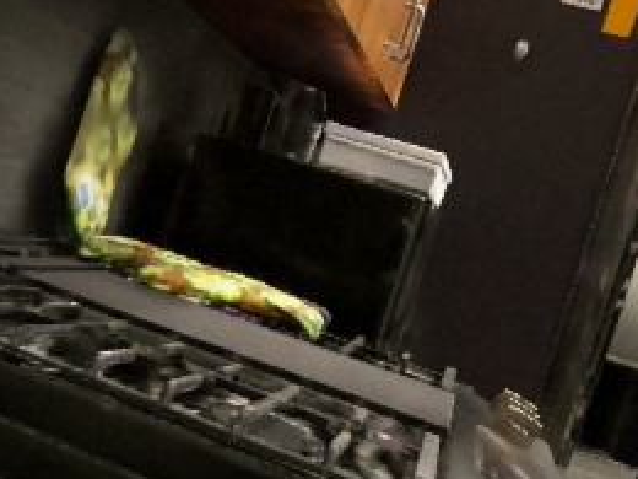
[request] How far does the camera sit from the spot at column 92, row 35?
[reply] Roughly 4 feet.
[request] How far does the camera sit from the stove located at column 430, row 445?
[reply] Roughly 3 feet.
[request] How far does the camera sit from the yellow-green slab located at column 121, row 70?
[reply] Roughly 4 feet.
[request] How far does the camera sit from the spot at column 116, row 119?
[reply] Roughly 4 feet.
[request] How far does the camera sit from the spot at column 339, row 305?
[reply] Roughly 5 feet.
